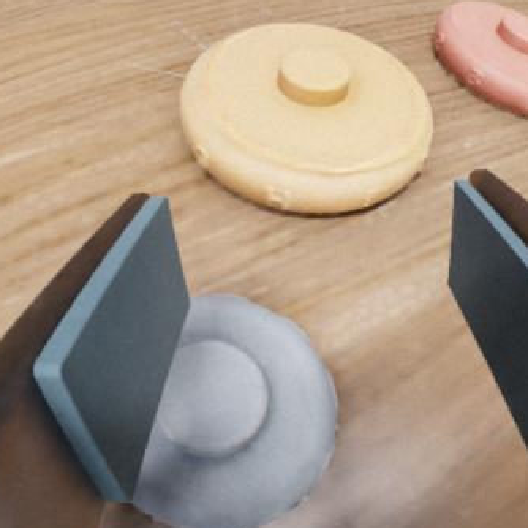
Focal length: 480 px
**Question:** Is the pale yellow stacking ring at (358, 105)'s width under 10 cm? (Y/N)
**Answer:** Y

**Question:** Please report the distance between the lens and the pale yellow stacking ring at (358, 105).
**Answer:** Roughly 16.0 cm

